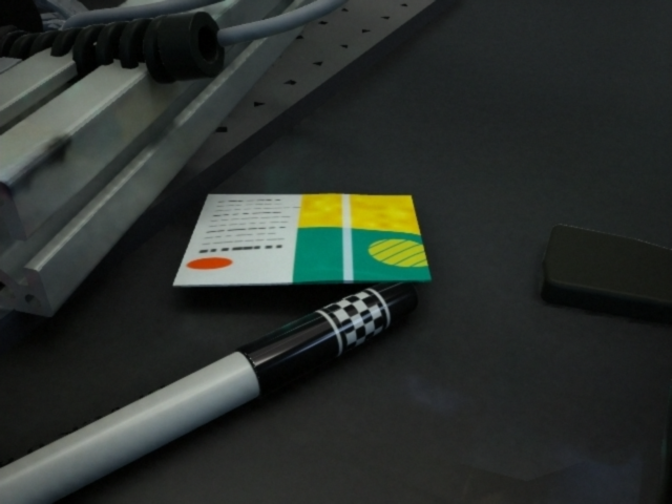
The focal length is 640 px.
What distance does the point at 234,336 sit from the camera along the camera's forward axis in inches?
6.69

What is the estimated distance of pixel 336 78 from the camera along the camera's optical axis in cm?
28.9

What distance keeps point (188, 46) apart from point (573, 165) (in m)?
0.151

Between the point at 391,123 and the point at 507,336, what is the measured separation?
0.419ft

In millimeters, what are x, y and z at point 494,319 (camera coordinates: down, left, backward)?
(19, -44, -177)

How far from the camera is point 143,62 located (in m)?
0.190

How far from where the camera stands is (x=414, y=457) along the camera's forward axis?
0.142 m

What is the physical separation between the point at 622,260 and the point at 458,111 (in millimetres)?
119

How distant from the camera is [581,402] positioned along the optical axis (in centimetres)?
15.5

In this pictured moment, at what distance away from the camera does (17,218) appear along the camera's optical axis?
143 millimetres

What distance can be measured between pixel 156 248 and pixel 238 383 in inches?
2.87

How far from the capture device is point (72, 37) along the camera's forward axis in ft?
0.642

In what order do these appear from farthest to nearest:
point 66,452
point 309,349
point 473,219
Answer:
point 473,219 → point 309,349 → point 66,452

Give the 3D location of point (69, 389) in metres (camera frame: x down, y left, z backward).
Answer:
(0.033, 0.065, -0.155)

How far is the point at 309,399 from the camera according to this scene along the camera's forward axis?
0.154 meters

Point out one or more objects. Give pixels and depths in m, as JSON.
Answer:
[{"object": "felt pen", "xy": [164, 414], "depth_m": 0.135}]

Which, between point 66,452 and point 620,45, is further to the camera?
point 620,45

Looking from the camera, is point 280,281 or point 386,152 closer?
point 280,281
